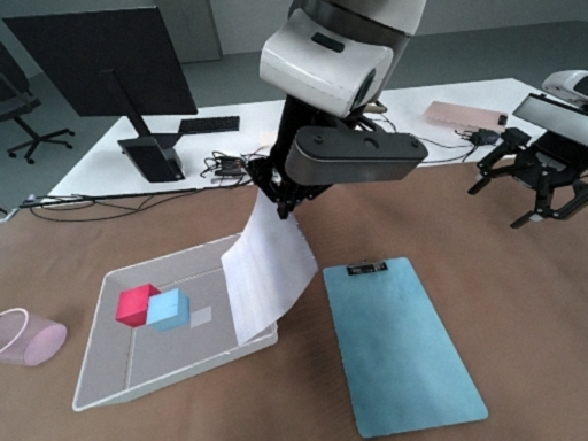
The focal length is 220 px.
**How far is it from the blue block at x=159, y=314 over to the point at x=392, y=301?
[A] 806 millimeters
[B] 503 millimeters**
[B] 503 millimeters

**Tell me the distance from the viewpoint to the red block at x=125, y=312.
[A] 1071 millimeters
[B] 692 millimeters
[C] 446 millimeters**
[C] 446 millimeters

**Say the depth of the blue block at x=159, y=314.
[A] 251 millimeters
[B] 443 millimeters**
[B] 443 millimeters

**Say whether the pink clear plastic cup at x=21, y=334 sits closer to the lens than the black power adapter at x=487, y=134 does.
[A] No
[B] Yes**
[B] Yes

